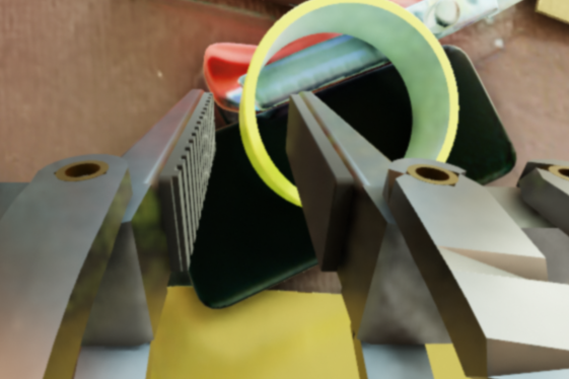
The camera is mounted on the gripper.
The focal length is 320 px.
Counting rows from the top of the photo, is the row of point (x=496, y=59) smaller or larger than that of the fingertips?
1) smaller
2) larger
1) smaller
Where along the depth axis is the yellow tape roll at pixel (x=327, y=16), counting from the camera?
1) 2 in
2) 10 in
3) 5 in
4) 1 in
3) 5 in
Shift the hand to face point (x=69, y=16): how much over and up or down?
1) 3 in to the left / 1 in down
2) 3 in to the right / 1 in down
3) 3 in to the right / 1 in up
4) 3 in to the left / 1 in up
4) 3 in to the left / 1 in up
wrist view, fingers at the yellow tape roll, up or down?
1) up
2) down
1) up
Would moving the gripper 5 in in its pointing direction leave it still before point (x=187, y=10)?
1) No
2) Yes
1) No
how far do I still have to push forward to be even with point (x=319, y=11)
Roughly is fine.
1 in
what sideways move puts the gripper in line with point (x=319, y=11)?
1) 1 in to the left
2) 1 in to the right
2) 1 in to the right
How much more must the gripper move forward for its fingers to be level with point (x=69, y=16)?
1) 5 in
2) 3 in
2) 3 in
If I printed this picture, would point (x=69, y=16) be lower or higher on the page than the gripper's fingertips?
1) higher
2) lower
1) higher
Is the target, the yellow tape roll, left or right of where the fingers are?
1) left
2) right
2) right
